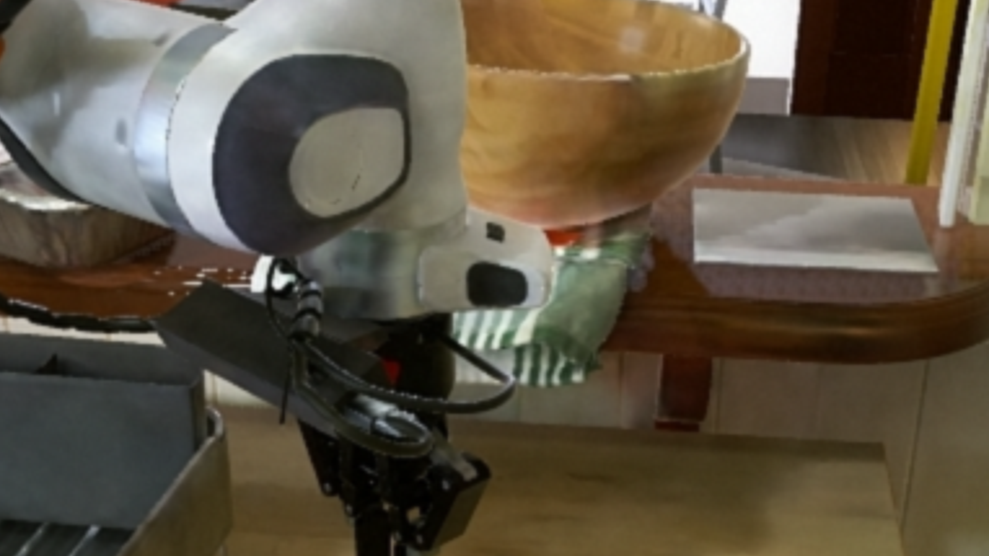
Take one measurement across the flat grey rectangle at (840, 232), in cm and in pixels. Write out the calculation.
Real size ~ 16.6 cm
Opposite edges: (694, 225), (924, 236)
Size in the image = sqrt((924 - 694)**2 + (236 - 225)**2) = 230 px
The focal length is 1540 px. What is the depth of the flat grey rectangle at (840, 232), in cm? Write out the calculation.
Distance from the camera = focal length * real size / size in the image = 1540 * 16.6 / 230 = 111.1 cm
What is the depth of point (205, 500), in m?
0.87
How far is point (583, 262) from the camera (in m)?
1.04
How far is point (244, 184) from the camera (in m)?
0.64
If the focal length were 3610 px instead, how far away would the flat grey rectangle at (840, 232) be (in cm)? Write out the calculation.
Distance from the camera = focal length * real size / size in the image = 3610 * 16.6 / 230 = 260.5 cm
